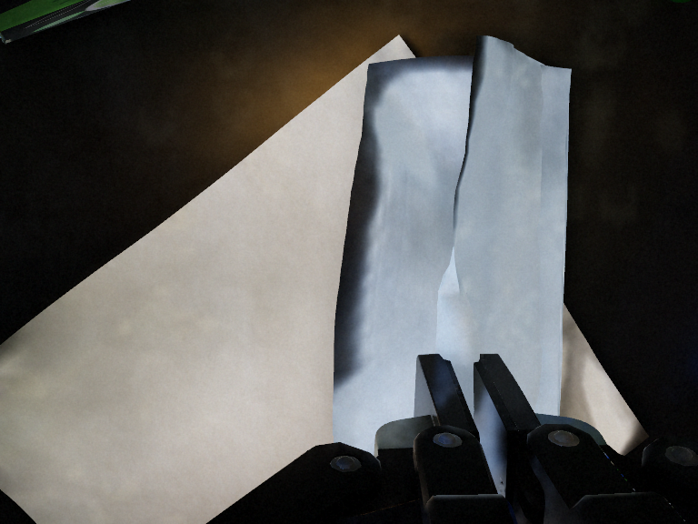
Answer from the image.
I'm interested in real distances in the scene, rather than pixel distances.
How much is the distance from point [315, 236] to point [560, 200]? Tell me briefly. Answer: Straight line: 3.1 inches.
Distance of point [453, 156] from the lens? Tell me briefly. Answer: 7.9 inches or so.
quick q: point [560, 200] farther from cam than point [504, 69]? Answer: yes
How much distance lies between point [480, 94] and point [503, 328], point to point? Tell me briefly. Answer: Just about 3.0 inches.
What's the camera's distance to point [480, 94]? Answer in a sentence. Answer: The depth is 6.6 inches.
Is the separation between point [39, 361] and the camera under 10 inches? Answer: yes
